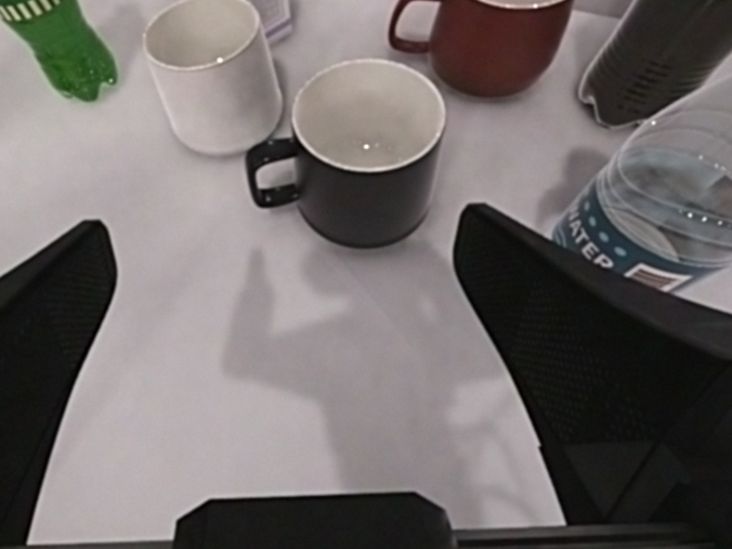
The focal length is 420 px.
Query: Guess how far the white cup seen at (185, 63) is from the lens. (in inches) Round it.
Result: Somewhere near 12 inches.
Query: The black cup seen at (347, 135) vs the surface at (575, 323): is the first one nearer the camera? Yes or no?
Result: No.
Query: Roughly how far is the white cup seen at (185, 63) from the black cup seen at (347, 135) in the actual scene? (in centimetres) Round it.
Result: Straight line: 15 centimetres.
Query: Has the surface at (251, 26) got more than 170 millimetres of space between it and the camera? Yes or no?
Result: Yes.
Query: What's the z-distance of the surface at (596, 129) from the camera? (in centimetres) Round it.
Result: The camera is 33 centimetres from the surface at (596, 129).
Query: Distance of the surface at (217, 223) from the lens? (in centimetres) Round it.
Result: About 29 centimetres.
